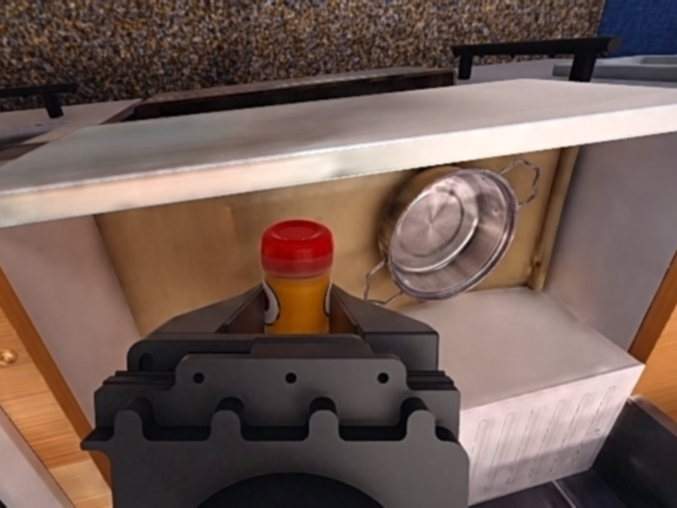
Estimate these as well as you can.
**Question:** Which one's further back, the spot at [584, 2] or the spot at [518, 466]?
**Answer:** the spot at [584, 2]

**Question:** What's the range from the camera to the spot at [478, 165]? Measure in inches. No need to be exact.
**Answer:** ~10 inches

**Question:** As seen in the photo, which lies farther from the camera: the silver metal container at [429, 256] or the spot at [254, 272]?
**Answer:** the silver metal container at [429, 256]

**Question:** How do the spot at [314, 52] and the spot at [533, 271] compare, which is closer to the camera?
**Answer:** the spot at [533, 271]

**Question:** how far is it the silver metal container at [429, 256] to the spot at [39, 308]
Measure in inches. No need to be exact.
**Answer:** ~10 inches

**Question:** Depth of the spot at [39, 308] from the viewer? Measure in inches. No need to be exact.
**Answer:** ~5 inches

